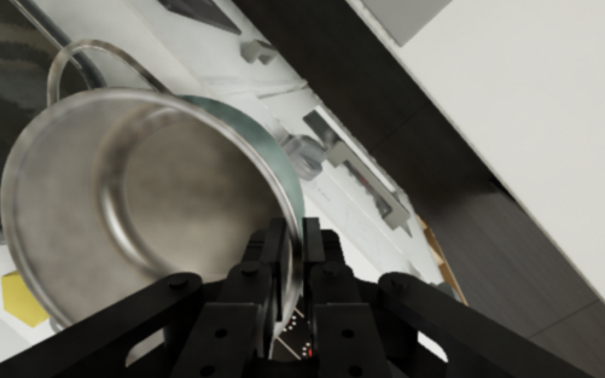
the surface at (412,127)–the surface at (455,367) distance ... 71.0 cm
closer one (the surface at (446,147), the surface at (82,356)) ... The surface at (82,356)
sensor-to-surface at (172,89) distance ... 21.7 cm
